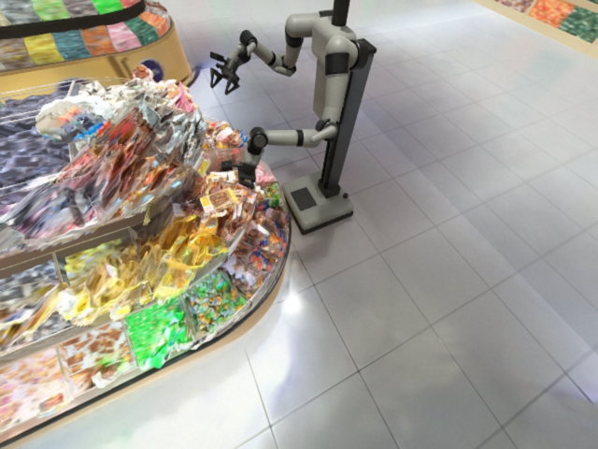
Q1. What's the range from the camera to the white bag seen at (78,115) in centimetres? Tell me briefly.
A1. Roughly 58.2 cm from the viewpoint.

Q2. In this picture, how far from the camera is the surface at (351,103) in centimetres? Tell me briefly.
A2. Somewhere near 120.3 cm.

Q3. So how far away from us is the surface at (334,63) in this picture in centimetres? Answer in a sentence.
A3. It's 80.4 cm away.

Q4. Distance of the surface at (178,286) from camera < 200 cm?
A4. Yes

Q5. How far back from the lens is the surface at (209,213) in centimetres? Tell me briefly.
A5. Somewhere near 80.9 cm.

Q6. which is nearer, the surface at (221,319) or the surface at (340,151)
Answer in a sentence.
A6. The surface at (221,319) is closest.

